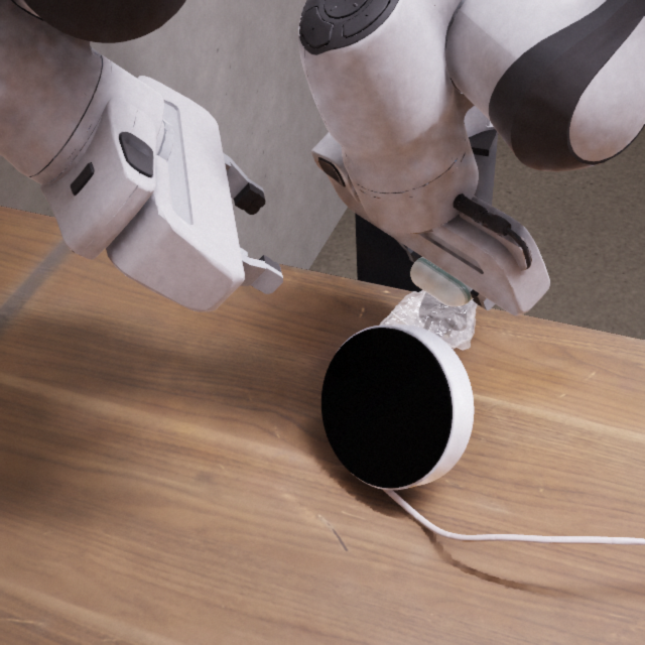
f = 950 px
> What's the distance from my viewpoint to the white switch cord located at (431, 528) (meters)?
~0.679 metres
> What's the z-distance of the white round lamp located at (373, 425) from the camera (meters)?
~0.694 metres
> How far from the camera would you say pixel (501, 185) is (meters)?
~2.494 metres
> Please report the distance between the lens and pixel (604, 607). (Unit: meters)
~0.635 metres
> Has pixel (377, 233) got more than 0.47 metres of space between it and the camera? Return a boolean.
true
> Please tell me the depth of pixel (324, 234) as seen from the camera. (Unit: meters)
~2.330 metres
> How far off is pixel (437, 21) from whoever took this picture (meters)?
~0.580 metres
